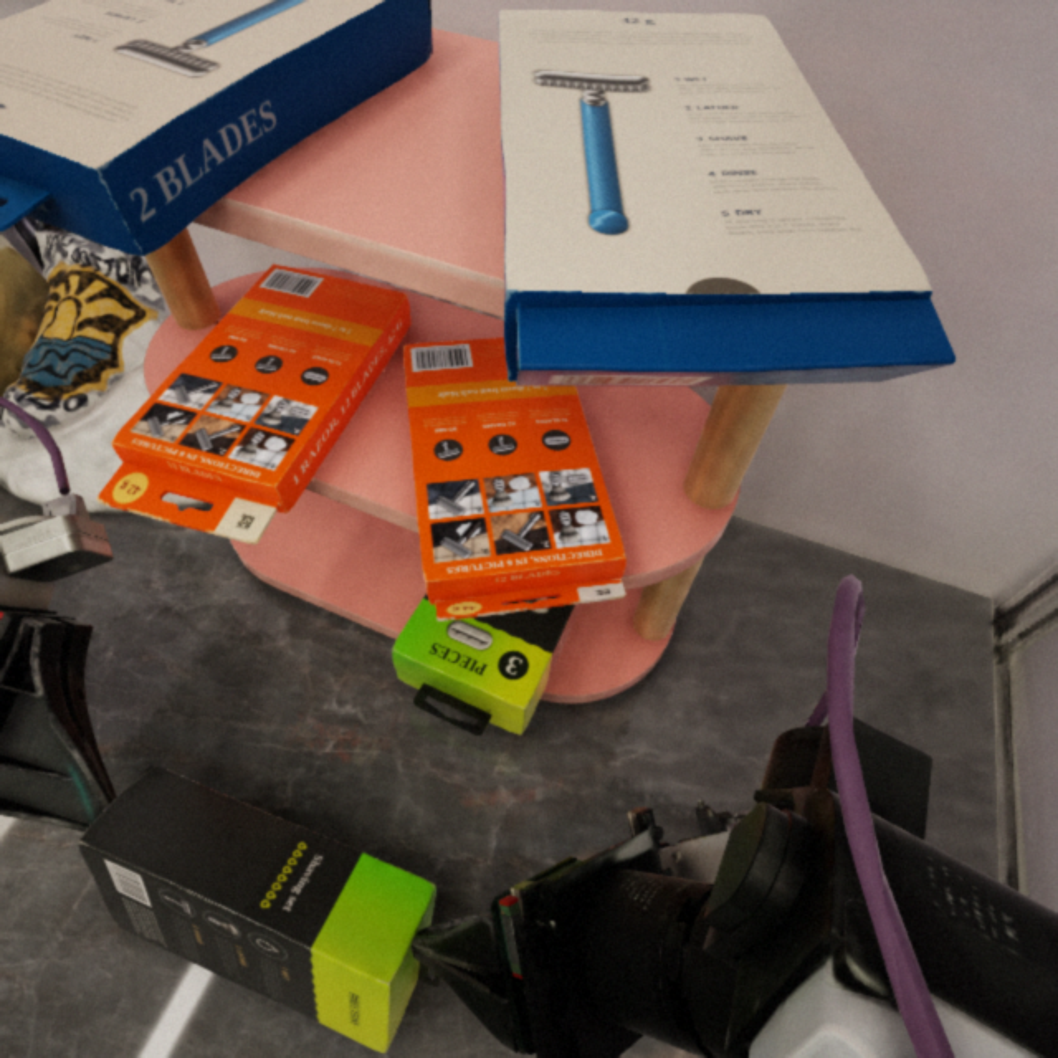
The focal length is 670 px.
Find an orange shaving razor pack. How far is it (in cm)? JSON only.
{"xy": [541, 508], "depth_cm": 34.5}
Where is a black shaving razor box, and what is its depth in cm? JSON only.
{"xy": [243, 878], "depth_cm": 34.0}
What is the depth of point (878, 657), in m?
0.546
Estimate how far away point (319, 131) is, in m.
0.277
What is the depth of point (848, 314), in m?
0.174
